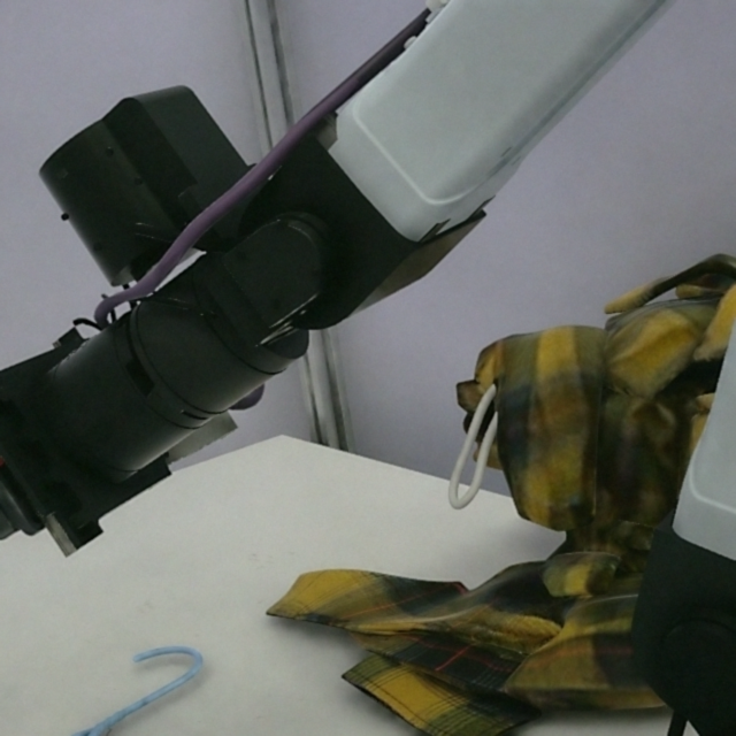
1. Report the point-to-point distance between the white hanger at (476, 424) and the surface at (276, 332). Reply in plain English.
Measured in 3D, the distance from the white hanger at (476, 424) to the surface at (276, 332) is 31.5 centimetres.
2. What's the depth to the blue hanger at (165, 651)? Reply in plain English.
The camera depth at the blue hanger at (165, 651) is 95.1 centimetres.
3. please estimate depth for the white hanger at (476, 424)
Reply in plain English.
The white hanger at (476, 424) has a depth from the camera of 90.9 centimetres.
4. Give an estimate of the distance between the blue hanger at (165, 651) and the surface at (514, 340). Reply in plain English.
The distance from the blue hanger at (165, 651) to the surface at (514, 340) is 27.5 centimetres.
